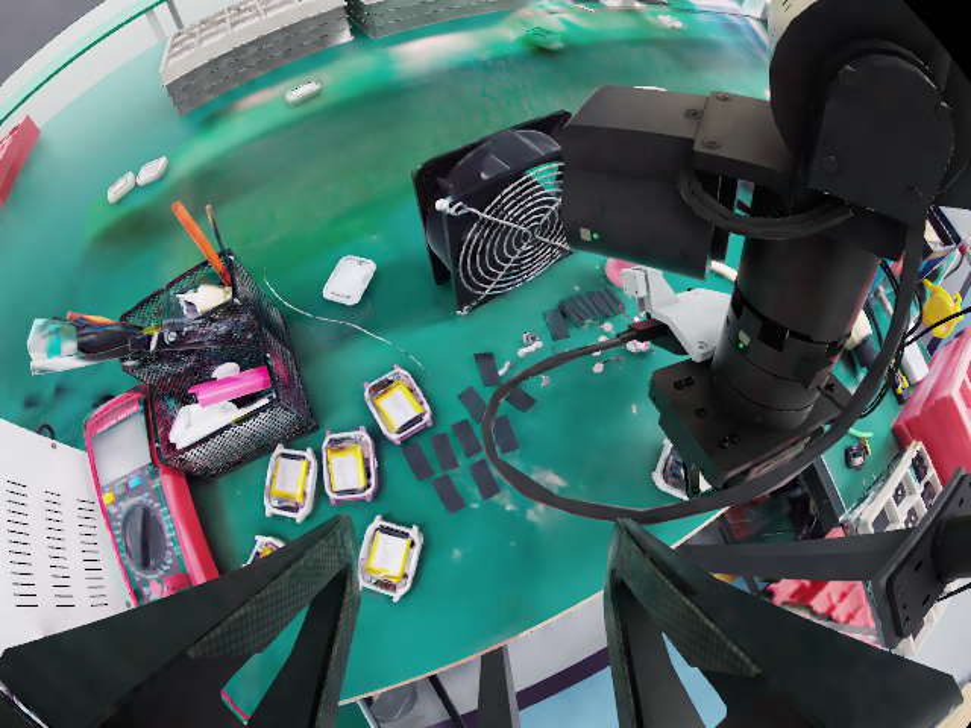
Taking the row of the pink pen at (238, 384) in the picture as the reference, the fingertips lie below it.
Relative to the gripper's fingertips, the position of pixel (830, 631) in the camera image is lower.
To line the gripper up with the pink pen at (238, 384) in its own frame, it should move 0.166m left and 0.028m down.
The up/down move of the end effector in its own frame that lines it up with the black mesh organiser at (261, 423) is 0.046m down.
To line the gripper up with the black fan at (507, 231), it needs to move 0.013m right.
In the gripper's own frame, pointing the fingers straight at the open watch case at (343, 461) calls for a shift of 0.095m left and 0.081m down.
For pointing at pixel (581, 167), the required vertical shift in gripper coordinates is up.
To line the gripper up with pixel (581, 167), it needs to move 0.036m right.
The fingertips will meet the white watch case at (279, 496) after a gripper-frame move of 0.140m left, 0.101m down and 0.135m forward.
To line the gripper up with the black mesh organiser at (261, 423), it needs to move 0.141m left.
